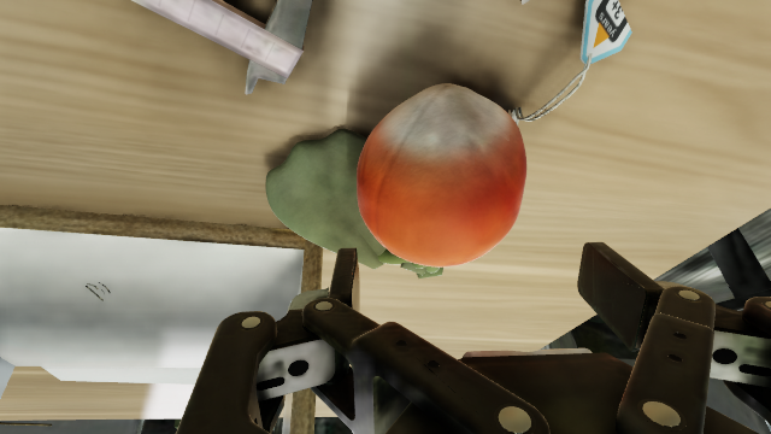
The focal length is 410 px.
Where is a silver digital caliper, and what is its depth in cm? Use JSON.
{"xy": [275, 63], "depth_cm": 17.0}
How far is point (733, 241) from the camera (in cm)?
64.1
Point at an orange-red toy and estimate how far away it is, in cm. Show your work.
Location: (436, 201)
Opposite edges: (435, 85), (507, 233)
Apparent size = √((507 − 435)² + (233 − 85)²) = 165 px
True size ≈ 6.5 cm
Depth = focal length × true size / apparent size = 410 × 6.5 / 165 = 16.2 cm
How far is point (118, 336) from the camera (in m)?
0.392
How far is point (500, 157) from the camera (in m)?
0.155
